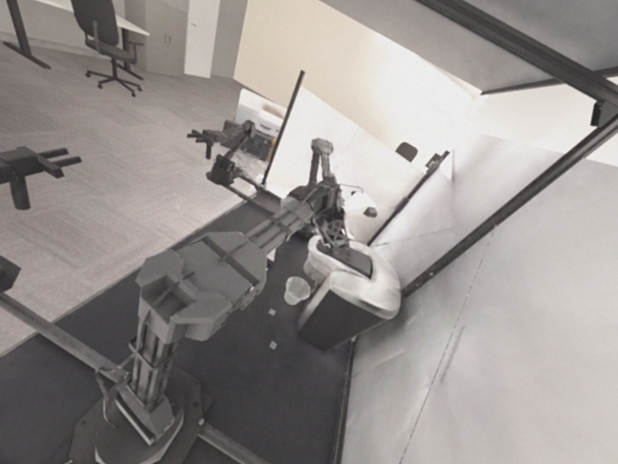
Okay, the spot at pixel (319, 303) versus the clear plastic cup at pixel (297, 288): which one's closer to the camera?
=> spot at pixel (319, 303)
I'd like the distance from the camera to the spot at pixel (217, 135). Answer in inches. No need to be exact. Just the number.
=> 36
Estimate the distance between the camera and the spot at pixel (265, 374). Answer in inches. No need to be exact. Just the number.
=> 24
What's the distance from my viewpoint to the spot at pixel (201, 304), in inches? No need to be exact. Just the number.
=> 8
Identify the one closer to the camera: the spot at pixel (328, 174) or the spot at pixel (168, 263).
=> spot at pixel (168, 263)
